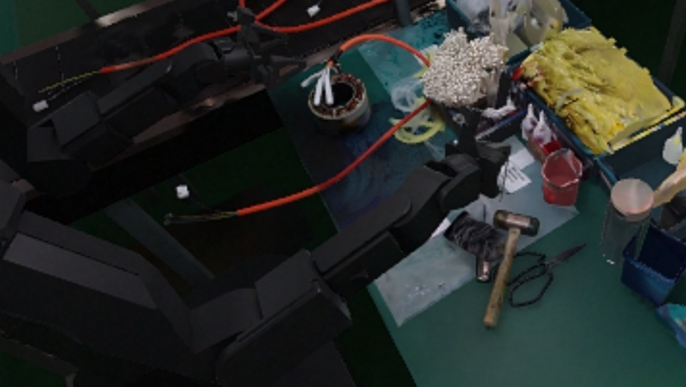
**Question:** The point at (528,264) closer than 46 centimetres to the lens? Return a boolean.
**Answer:** False

**Question:** Tell me which of the point at (114,370) and the point at (554,76) sits nearer to the lens. Reply in plain English.
**Answer:** Weighing the point at (114,370) against the point at (554,76) for camera distance, the nearer is the point at (554,76).

**Question:** What is the distance between the point at (417,374) and the point at (316,58), measured point to point? Reply in plain English.
**Answer:** The point at (316,58) lies at a distance from the point at (417,374) of about 78.8 centimetres.

**Question:** How far apart, point to point, are the point at (528,264) and the point at (554,76)? Reply in plain English.
**Answer:** Measured point to point, the point at (528,264) and the point at (554,76) are 36.6 centimetres apart.

**Question:** quick q: the point at (316,58) under 80 centimetres from the cam? Return a boolean.
**Answer:** False

